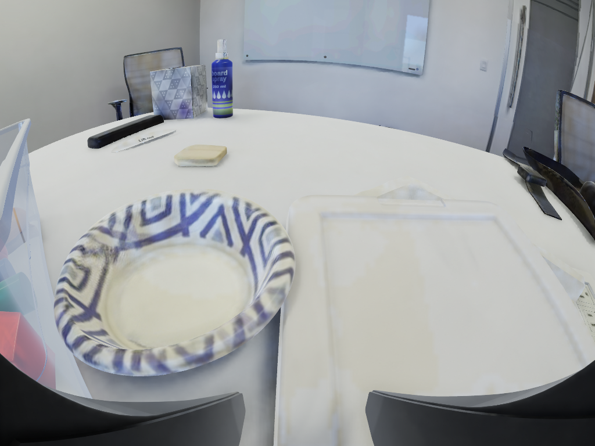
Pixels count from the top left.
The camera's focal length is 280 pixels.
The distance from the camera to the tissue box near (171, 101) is 591 millimeters.
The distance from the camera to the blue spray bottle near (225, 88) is 574 millimeters.
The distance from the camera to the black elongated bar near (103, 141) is 444 millimeters.
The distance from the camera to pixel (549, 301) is 129 millimeters.
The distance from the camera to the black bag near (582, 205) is 285 millimeters.
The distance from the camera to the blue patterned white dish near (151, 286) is 170 millimeters.
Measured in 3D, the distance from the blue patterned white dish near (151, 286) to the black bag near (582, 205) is 586 millimeters.
